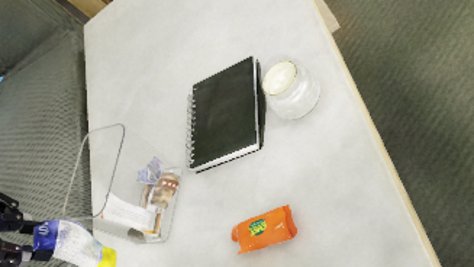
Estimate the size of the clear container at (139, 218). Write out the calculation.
True span ~ 17.7 cm
Opposite edges: (73, 167), (178, 198)
Apparent span = sqrt((178 - 73)**2 + (198 - 167)**2) = 109 px
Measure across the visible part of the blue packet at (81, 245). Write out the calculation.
True span ~ 11.3 cm
Opposite edges: (33, 228), (117, 258)
Apparent span = sqrt((117 - 33)**2 + (258 - 228)**2) = 89 px
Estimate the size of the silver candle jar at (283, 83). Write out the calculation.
True span ~ 9.1 cm
Opposite edges: (269, 69), (311, 110)
Apparent span = sqrt((311 - 269)**2 + (110 - 69)**2) = 59 px
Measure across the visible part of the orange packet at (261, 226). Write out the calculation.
True span ~ 4.8 cm
Opposite edges: (258, 215), (268, 246)
Apparent span = sqrt((268 - 258)**2 + (246 - 215)**2) = 33 px
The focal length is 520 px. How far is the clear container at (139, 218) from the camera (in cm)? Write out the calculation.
Depth = focal length * true span / apparent span = 520 * 17.7 / 109 = 84.4 cm
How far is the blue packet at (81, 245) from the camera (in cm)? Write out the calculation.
Depth = focal length * true span / apparent span = 520 * 11.3 / 89 = 66.0 cm
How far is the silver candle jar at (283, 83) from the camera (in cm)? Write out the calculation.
Depth = focal length * true span / apparent span = 520 * 9.1 / 59 = 80.2 cm
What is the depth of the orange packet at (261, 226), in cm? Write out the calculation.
Depth = focal length * true span / apparent span = 520 * 4.8 / 33 = 75.6 cm
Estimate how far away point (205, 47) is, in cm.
102.4
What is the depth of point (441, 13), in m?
1.277
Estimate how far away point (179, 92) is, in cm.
101.7
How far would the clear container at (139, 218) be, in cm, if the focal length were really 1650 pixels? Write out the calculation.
Depth = focal length * true span / apparent span = 1650 * 17.7 / 109 = 267.9 cm
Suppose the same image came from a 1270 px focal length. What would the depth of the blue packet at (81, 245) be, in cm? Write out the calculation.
Depth = focal length * true span / apparent span = 1270 * 11.3 / 89 = 161.2 cm
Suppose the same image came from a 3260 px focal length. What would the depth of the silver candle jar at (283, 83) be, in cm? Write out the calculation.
Depth = focal length * true span / apparent span = 3260 * 9.1 / 59 = 502.8 cm
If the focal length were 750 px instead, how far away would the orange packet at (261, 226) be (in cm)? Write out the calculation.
Depth = focal length * true span / apparent span = 750 * 4.8 / 33 = 109.1 cm
